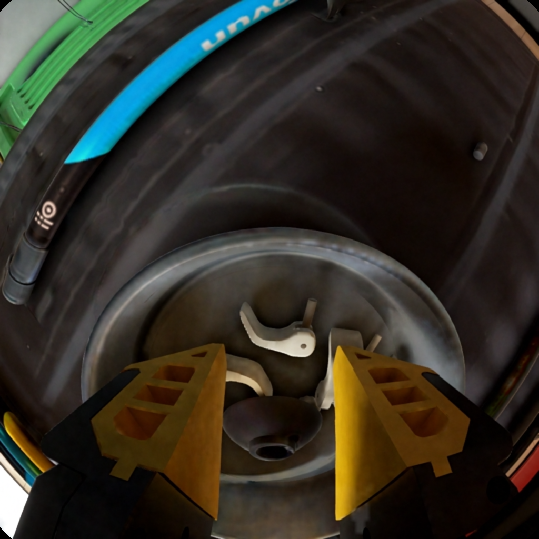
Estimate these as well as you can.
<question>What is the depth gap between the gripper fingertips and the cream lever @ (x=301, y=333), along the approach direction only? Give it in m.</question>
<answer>0.008m</answer>
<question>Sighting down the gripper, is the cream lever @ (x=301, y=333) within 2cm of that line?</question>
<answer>yes</answer>
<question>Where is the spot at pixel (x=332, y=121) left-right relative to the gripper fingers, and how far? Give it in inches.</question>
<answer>right 1.0in</answer>
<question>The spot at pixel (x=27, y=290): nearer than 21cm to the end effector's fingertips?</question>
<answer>yes</answer>
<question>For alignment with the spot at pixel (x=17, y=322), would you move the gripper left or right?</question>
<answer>left</answer>
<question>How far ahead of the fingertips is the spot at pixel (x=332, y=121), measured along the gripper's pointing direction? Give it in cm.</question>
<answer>6.4cm</answer>
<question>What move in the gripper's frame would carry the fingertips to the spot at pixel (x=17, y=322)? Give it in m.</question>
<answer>left 0.182m, down 0.016m, forward 0.013m</answer>
